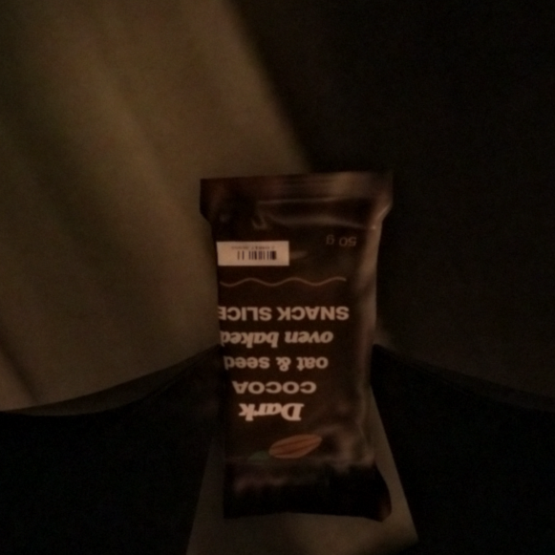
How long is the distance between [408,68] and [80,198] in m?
0.158

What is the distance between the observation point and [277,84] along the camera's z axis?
0.140 meters

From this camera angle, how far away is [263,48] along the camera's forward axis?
138 millimetres

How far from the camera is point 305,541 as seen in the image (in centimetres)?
16.2

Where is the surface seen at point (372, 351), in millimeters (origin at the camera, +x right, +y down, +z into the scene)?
(35, 27, 116)

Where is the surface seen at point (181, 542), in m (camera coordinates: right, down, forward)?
(-0.023, 0.065, 0.078)

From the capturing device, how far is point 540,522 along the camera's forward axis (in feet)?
0.147

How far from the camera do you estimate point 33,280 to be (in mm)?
145

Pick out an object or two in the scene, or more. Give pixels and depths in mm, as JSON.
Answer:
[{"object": "dark brown snack bar", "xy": [300, 431], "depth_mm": 122}]

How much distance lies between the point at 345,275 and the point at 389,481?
0.122m

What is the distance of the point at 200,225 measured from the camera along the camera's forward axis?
14.5 cm

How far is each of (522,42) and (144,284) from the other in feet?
0.670

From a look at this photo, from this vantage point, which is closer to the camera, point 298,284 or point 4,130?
point 298,284

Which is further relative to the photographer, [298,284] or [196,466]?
[298,284]

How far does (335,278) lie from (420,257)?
64 mm

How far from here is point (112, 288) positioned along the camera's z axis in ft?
0.480

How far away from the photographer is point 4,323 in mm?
146

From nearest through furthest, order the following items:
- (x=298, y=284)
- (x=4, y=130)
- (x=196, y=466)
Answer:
1. (x=196, y=466)
2. (x=298, y=284)
3. (x=4, y=130)
